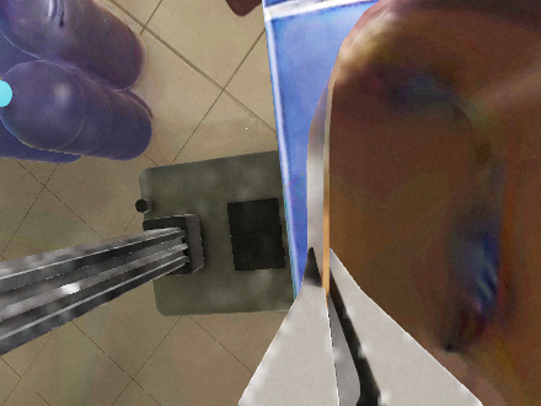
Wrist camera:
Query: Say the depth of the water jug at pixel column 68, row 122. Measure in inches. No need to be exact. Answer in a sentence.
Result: The estimated depth of the water jug at pixel column 68, row 122 from the camera is 31 inches.
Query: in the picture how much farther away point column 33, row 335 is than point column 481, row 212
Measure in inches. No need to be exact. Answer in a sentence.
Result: Compared with point column 481, row 212, point column 33, row 335 is farther from the lens by 9 inches.
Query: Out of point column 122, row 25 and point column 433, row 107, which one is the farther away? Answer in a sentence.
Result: Between point column 122, row 25 and point column 433, row 107, the greater distance from the camera belongs to point column 122, row 25.
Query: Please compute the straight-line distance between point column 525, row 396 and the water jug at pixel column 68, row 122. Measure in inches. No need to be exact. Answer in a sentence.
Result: The water jug at pixel column 68, row 122 lies at a distance from point column 525, row 396 of about 38 inches.
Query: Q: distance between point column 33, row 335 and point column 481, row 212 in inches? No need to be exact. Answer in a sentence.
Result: From point column 33, row 335 to point column 481, row 212 it is 20 inches.
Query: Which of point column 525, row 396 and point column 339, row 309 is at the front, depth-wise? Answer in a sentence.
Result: Of point column 525, row 396 and point column 339, row 309, the shallower in depth is point column 339, row 309.
